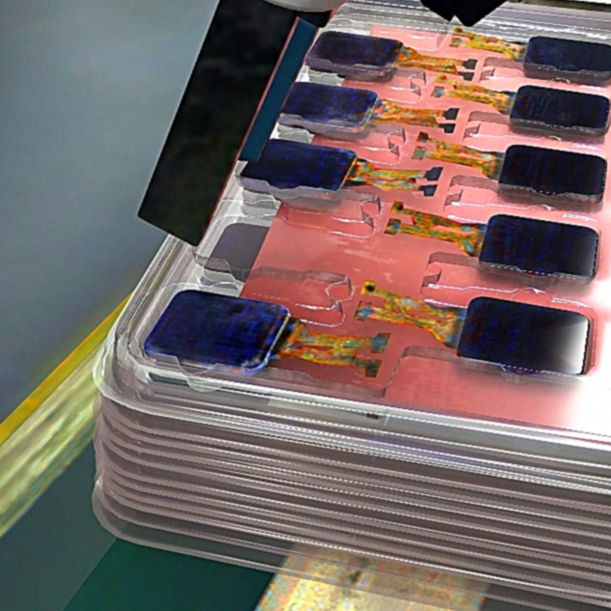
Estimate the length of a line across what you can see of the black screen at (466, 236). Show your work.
Physical span ≈ 7.1 cm
Edge pixels: (387, 225), (596, 256)
Span in the image = √((596 − 387)² + (256 − 225)²) = 211 px
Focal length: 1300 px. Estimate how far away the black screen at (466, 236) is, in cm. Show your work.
Distance from the camera = focal length × physical span ÷ span in the image = 1300 × 7.1 ÷ 211 = 43.7 cm
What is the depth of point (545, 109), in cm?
52.4
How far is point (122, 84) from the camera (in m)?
2.328
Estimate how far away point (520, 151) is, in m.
0.495
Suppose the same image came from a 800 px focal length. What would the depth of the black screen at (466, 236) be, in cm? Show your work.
Distance from the camera = focal length × physical span ÷ span in the image = 800 × 7.1 ÷ 211 = 26.9 cm
